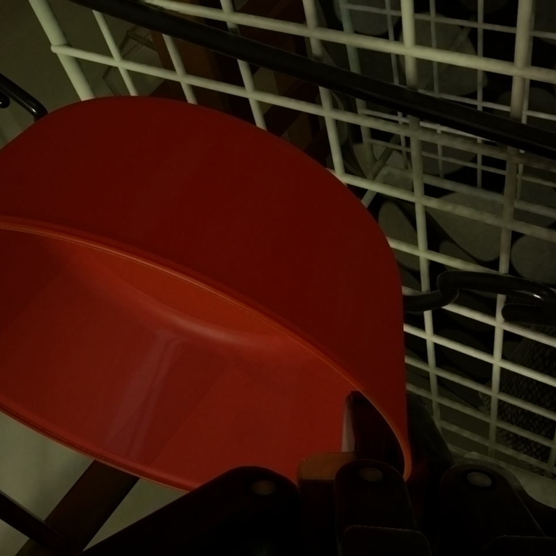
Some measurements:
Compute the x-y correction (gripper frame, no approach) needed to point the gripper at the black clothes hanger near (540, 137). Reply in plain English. Shift 3.8 centimeters right and 6.6 centimeters up.
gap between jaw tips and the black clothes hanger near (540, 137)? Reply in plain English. Roughly 7.8 centimeters.
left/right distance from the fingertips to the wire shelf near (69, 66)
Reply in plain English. 9.8 centimeters left, more or less.
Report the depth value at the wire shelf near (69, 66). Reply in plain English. Somewhere near 26.2 centimeters.
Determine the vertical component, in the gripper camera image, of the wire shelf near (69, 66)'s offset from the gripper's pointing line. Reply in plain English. Move 8.6 centimeters up.
